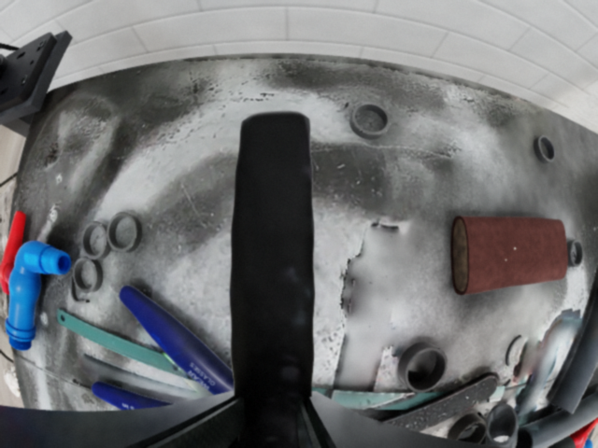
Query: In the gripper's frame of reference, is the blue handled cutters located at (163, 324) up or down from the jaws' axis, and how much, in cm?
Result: It's 1.1cm up in the gripper's frame.
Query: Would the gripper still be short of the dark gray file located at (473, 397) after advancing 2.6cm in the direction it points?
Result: Yes.
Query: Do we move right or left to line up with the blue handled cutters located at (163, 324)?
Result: Left, that's it.
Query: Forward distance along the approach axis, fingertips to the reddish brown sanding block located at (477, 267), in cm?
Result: 4.9cm from the fingertips.
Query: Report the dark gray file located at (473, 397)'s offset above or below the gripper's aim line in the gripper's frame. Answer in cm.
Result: Move the gripper 4.3cm down.
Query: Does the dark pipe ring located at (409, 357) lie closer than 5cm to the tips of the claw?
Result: No.
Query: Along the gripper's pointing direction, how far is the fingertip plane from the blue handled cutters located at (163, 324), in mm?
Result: 52mm forward.
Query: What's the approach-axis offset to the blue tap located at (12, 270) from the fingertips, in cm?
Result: Still 4.0cm.
